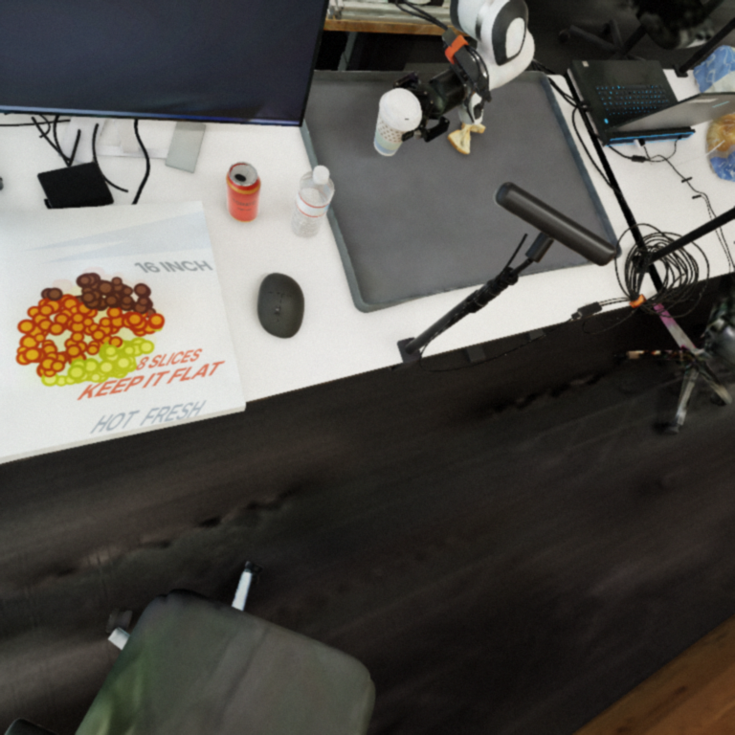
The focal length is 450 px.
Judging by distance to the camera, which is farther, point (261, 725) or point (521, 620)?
point (521, 620)

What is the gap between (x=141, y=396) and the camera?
2.550ft

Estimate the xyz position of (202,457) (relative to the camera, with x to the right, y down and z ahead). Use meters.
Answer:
(-0.554, 0.304, 1.523)

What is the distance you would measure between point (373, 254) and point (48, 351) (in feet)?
2.179

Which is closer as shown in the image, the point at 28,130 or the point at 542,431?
the point at 28,130

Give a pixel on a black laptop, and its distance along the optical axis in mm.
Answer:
(638,97), 1447 mm

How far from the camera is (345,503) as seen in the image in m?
1.626

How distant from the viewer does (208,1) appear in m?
0.679

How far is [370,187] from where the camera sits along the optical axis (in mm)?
1095

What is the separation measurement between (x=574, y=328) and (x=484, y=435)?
2.419 feet

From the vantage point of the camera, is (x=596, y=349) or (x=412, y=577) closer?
(x=412, y=577)

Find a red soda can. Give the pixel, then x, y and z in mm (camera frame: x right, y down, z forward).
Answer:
(238,179), at (-246, -359, 866)

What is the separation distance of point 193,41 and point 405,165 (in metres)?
0.557

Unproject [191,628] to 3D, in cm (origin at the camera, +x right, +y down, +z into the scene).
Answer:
(-36.1, 53.7, 93.3)

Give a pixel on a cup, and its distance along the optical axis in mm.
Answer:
(388,140), 997 mm

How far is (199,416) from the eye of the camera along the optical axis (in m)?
0.812

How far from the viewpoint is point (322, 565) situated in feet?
5.088

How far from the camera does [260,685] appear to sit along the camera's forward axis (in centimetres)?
94.1

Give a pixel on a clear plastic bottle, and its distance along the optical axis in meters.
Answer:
[307, 215], 0.918 meters

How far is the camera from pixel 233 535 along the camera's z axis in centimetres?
149.3

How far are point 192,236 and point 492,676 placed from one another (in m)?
1.742
